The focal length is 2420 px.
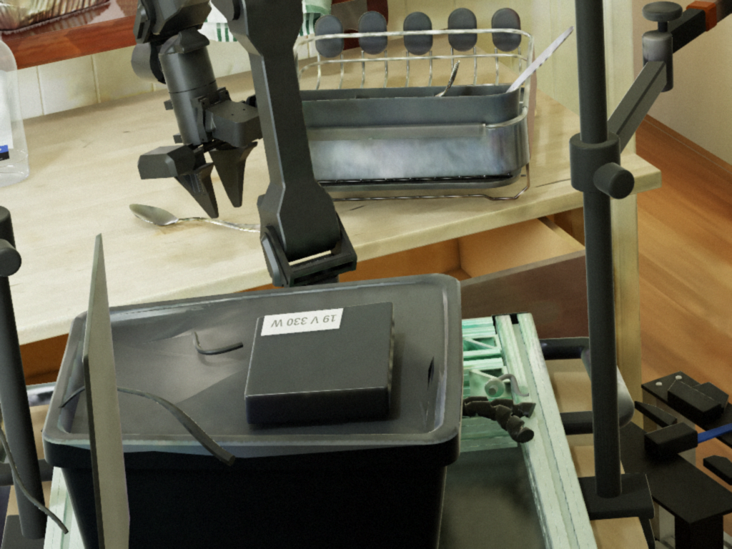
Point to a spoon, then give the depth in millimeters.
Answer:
(156, 217), 3028 millimeters

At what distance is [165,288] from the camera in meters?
2.849

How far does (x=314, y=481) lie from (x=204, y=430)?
0.112m

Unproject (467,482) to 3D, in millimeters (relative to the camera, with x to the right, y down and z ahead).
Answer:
(100, 205, 2387)

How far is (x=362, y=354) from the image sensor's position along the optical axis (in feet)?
7.067

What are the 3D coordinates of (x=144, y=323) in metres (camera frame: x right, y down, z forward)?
(-0.214, 0.047, 2.336)

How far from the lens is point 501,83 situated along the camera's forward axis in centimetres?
324.4

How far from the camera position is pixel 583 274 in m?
2.935

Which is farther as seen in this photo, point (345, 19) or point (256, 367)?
point (345, 19)

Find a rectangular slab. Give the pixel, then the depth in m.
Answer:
(102, 357), 1.912 m

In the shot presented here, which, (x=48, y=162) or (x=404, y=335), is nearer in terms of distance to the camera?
(x=404, y=335)

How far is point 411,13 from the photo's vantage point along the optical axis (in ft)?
10.698

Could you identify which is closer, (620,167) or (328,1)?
(620,167)

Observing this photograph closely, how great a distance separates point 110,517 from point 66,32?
4.920 ft

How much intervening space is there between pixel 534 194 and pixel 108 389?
3.855ft

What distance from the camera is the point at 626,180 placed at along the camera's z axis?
2.152 m

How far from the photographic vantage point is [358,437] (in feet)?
6.782

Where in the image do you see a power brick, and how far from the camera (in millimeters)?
(355, 351), 2159 millimeters

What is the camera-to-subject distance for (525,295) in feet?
9.554

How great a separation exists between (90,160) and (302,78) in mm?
380
